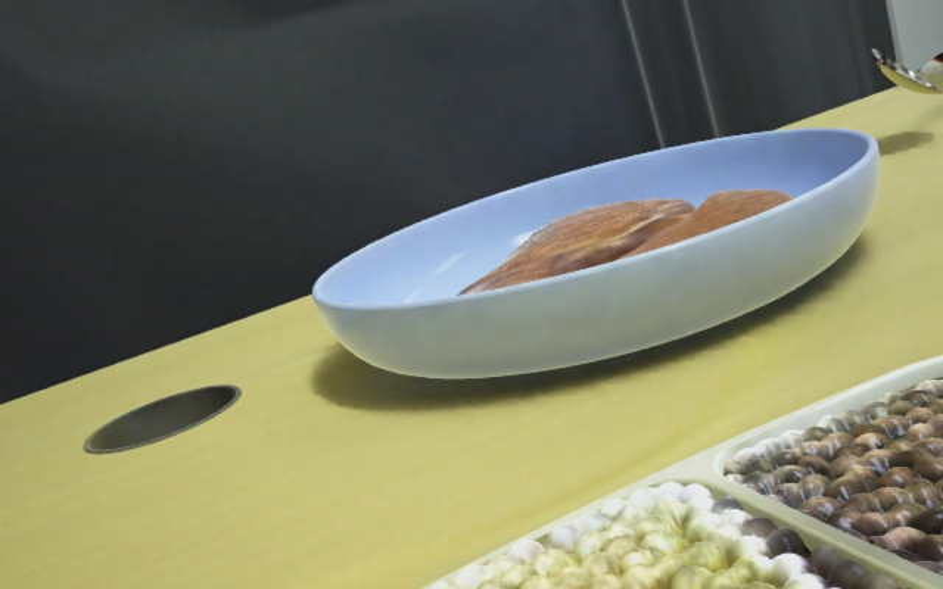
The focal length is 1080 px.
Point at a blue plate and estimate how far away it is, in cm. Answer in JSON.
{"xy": [733, 274], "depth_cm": 31.0}
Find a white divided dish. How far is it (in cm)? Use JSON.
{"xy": [697, 471], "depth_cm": 19.7}
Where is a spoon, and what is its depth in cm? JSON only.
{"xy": [895, 74], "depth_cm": 49.9}
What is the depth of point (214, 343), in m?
0.534
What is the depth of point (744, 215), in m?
0.369
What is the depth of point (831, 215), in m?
0.324
